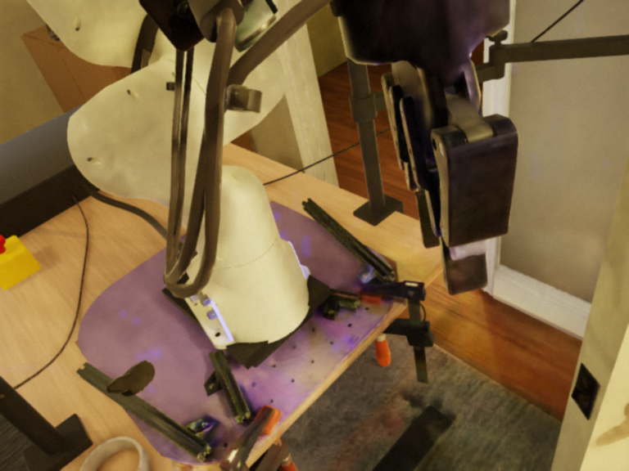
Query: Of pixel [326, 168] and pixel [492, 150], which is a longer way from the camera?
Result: pixel [326, 168]
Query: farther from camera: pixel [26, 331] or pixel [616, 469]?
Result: pixel [26, 331]
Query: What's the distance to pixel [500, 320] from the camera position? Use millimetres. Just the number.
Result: 1593
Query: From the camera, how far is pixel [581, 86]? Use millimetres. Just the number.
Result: 1062
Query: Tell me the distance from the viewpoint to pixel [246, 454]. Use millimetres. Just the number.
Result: 593
